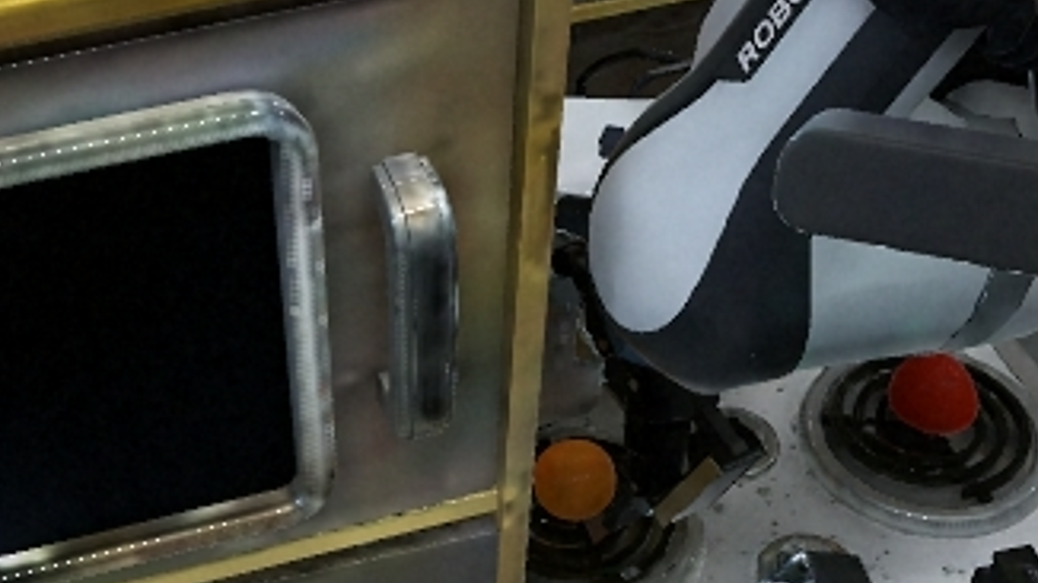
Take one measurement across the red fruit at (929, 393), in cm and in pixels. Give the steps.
Real size ≈ 4.4 cm
Edge pixels: (889, 393), (977, 393)
Size in the image = 977 - 889 = 88 px
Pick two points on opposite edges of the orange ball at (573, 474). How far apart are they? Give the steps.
Real size ≈ 4.0 cm
Edge pixels: (573, 440), (573, 518)
Size in the image = 518 - 440 = 78 px
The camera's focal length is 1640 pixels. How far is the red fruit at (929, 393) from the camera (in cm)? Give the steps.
Distance = focal length × real size / size in the image = 1640 × 4.4 / 88 = 82.0 cm
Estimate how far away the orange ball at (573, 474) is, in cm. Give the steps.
Distance = focal length × real size / size in the image = 1640 × 4.0 / 78 = 84.1 cm
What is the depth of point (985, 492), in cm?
85.7
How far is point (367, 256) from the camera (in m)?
0.543
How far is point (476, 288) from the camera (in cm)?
56.8
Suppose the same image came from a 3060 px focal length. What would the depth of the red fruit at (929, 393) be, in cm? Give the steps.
Distance = focal length × real size / size in the image = 3060 × 4.4 / 88 = 153.0 cm
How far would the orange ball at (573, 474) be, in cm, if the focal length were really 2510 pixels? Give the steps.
Distance = focal length × real size / size in the image = 2510 × 4.0 / 78 = 128.7 cm
